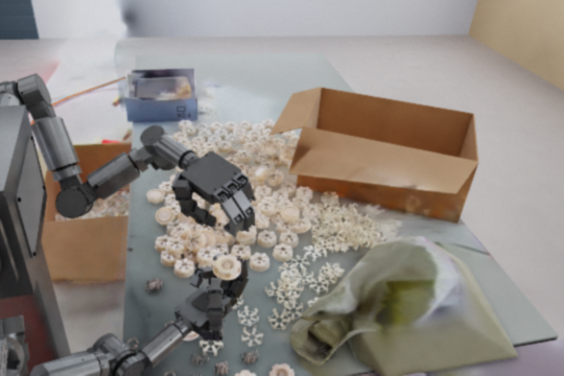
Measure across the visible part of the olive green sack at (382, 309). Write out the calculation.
Real size ≈ 54.9 cm
Opposite edges: (293, 325), (483, 293)
Apparent size = √((483 − 293)² + (325 − 293)²) = 193 px
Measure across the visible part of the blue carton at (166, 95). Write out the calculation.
Real size ≈ 37.1 cm
Opposite edges: (125, 95), (197, 95)
Apparent size = 197 − 125 = 72 px
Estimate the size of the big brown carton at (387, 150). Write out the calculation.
Real size ≈ 72.5 cm
Opposite edges: (274, 124), (475, 171)
Apparent size = √((475 − 274)² + (171 − 124)²) = 206 px
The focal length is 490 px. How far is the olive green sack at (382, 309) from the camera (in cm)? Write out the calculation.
Distance = focal length × real size ÷ apparent size = 490 × 54.9 ÷ 193 = 139.4 cm
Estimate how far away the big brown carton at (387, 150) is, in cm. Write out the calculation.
Distance = focal length × real size ÷ apparent size = 490 × 72.5 ÷ 206 = 172.5 cm
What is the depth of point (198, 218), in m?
1.094
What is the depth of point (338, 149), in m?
1.680
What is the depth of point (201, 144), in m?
2.145
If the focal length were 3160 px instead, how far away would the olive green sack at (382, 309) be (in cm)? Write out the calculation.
Distance = focal length × real size ÷ apparent size = 3160 × 54.9 ÷ 193 = 898.9 cm
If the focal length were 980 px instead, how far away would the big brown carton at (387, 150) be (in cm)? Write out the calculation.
Distance = focal length × real size ÷ apparent size = 980 × 72.5 ÷ 206 = 344.9 cm
